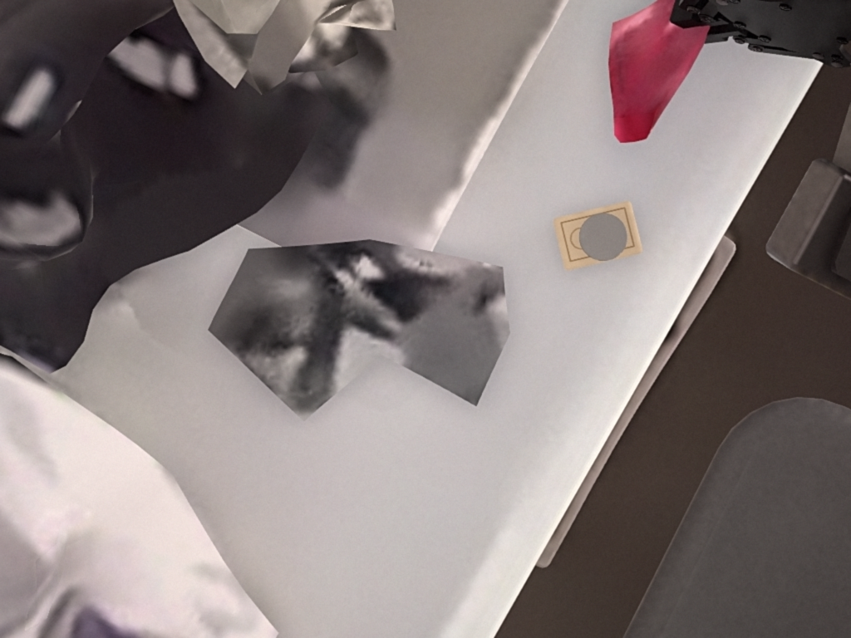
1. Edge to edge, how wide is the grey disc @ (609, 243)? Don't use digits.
two centimetres
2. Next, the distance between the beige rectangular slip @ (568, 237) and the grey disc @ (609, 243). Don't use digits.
two centimetres
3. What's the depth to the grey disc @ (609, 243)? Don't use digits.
one hundred forty-five centimetres
